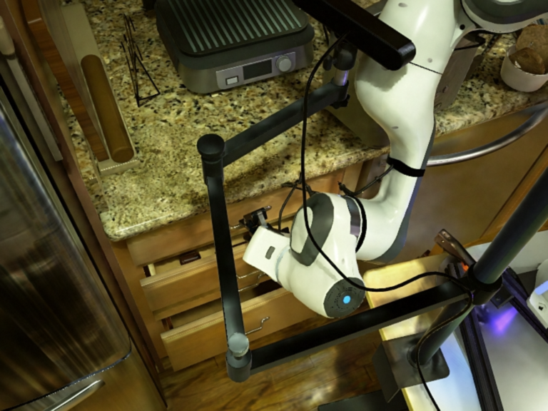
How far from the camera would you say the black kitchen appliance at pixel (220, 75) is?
41.3 in

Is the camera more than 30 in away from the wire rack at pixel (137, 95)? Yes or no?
yes

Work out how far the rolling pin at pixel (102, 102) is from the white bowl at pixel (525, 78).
34.0 in

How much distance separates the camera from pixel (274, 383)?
65.2 in

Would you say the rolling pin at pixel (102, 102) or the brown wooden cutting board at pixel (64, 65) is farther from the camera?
the rolling pin

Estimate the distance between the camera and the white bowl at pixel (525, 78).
43.1 in

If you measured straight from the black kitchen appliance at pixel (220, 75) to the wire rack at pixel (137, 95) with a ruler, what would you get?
7.0 in

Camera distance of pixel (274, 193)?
41.7 in

